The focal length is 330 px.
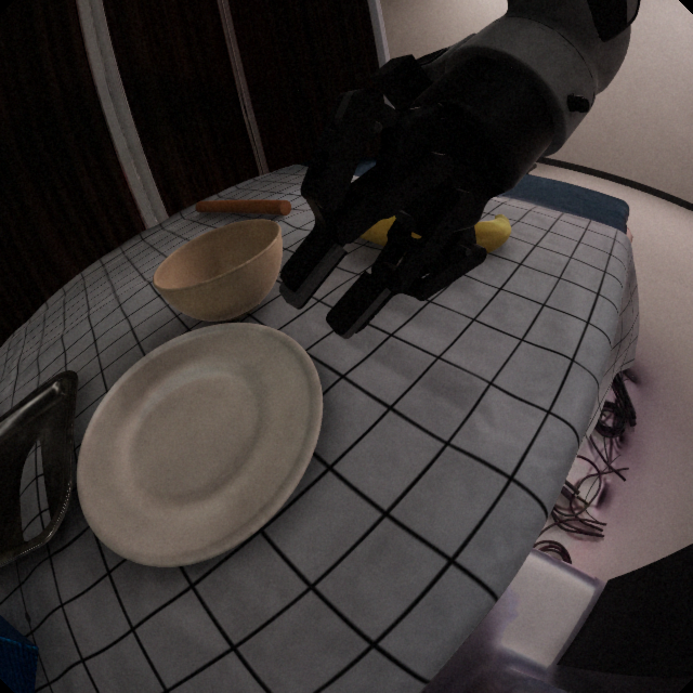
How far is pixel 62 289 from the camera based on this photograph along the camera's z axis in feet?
1.533

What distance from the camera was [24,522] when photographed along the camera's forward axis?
139 mm

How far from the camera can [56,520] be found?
12.9 cm

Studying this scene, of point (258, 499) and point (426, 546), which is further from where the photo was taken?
point (258, 499)

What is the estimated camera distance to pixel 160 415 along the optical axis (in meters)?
0.202

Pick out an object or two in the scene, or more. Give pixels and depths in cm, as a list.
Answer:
- white plate (148, 457): 17.7 cm
- beige bowl (253, 262): 22.6 cm
- silver tray (25, 423): 21.8 cm
- brown wooden stick (276, 208): 44.1 cm

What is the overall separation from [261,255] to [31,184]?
60.6 centimetres

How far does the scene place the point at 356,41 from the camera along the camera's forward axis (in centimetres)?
75.7

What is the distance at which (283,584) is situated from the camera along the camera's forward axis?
11.8 centimetres

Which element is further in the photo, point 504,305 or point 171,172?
point 171,172

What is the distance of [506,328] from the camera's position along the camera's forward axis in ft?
0.694

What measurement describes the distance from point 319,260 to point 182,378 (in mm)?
146

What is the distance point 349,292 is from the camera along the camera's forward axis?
191 millimetres

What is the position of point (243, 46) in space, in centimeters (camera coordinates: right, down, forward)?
(-30.0, -87.3, 64.6)

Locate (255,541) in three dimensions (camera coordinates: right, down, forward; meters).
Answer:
(-0.044, 0.094, 0.136)

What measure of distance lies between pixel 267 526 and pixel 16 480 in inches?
9.98

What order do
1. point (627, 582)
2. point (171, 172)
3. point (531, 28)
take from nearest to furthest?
point (531, 28)
point (627, 582)
point (171, 172)

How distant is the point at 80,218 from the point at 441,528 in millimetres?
760
